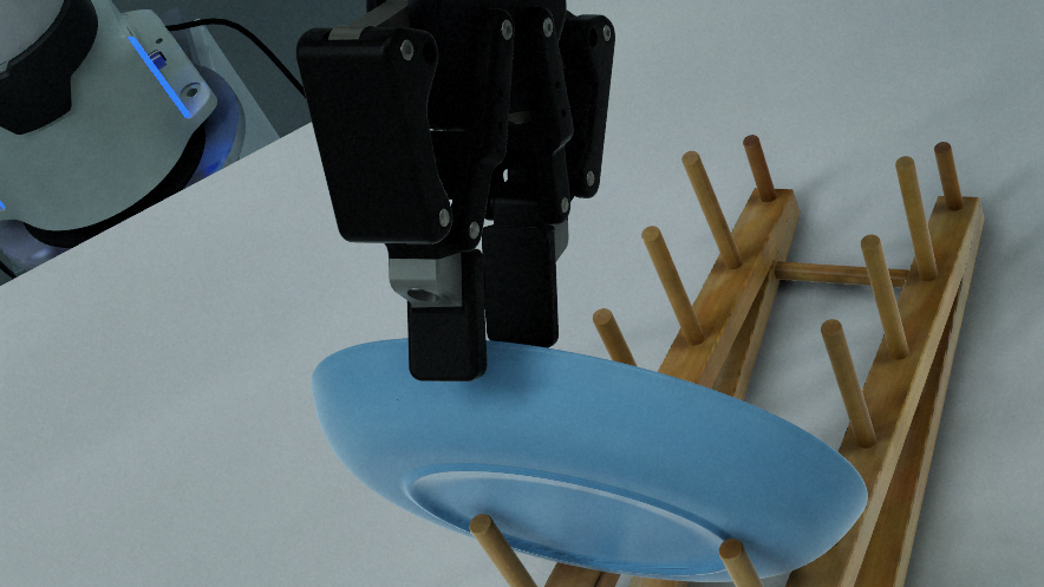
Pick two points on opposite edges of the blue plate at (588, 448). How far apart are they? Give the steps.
True span: about 18.4 cm
Edge pixels: (313, 398), (853, 523)
Span in pixels = sqrt((853 - 313)^2 + (523 - 398)^2) = 554 px
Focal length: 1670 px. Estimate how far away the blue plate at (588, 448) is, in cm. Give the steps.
Distance from the camera = focal length * true span / span in pixels = 1670 * 18.4 / 554 = 55.5 cm
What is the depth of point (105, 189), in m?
1.18
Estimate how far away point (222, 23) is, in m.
1.32
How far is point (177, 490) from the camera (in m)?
0.87
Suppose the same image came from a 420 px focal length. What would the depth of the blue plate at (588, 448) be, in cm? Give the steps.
Distance from the camera = focal length * true span / span in pixels = 420 * 18.4 / 554 = 13.9 cm
